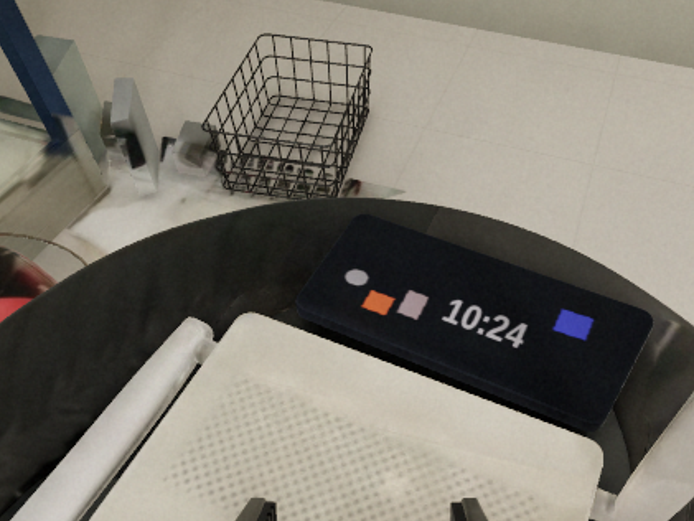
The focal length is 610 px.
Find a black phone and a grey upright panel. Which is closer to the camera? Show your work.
Black phone: pixel (378, 262), depth ≈ 29.1 cm
Grey upright panel: pixel (135, 131), depth ≈ 87.6 cm
Depths: 29.1 < 87.6
Closer: black phone
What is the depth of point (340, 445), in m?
0.217
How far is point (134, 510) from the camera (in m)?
0.203
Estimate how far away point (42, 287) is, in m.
0.610
